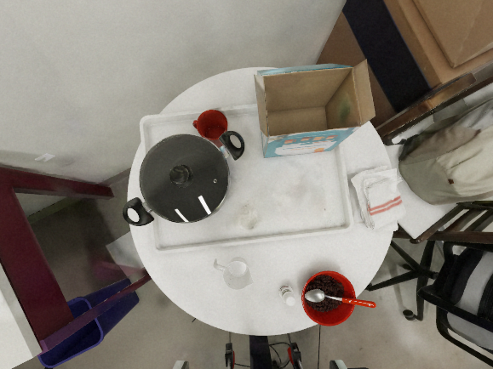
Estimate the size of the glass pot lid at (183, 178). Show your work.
Real size ≈ 24.5 cm
Edge pixels: (138, 178), (229, 178)
Size in pixels = 229 − 138 = 91 px
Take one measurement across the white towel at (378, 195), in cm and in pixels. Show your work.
Real size ≈ 18.1 cm
Edge pixels: (369, 170), (388, 223)
Size in pixels = √((388 − 369)² + (223 − 170)²) = 56 px
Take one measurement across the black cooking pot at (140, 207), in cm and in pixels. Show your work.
Real size ≈ 8.0 cm
Edge pixels: (127, 201), (146, 225)
Size in pixels = √((146 − 127)² + (225 − 201)²) = 31 px
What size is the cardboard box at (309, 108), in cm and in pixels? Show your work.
Real size ≈ 27.5 cm
Edge pixels: (258, 114), (372, 102)
Size in pixels = √((372 − 258)² + (114 − 102)²) = 115 px
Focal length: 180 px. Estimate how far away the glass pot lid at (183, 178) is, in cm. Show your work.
Depth = focal length × real size ÷ size in pixels = 180 × 24.5 ÷ 91 = 48.5 cm
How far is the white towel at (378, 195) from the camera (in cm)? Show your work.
Depth = focal length × real size ÷ size in pixels = 180 × 18.1 ÷ 56 = 58.2 cm
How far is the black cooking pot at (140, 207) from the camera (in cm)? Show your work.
Depth = focal length × real size ÷ size in pixels = 180 × 8.0 ÷ 31 = 46.5 cm
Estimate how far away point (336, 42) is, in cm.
88.8
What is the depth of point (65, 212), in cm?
132.8
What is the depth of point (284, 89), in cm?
49.5
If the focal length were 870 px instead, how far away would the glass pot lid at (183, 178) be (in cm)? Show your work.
Depth = focal length × real size ÷ size in pixels = 870 × 24.5 ÷ 91 = 234.2 cm
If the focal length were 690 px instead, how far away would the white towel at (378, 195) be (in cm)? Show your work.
Depth = focal length × real size ÷ size in pixels = 690 × 18.1 ÷ 56 = 223.0 cm
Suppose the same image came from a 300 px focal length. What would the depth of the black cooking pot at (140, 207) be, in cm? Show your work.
Depth = focal length × real size ÷ size in pixels = 300 × 8.0 ÷ 31 = 77.4 cm
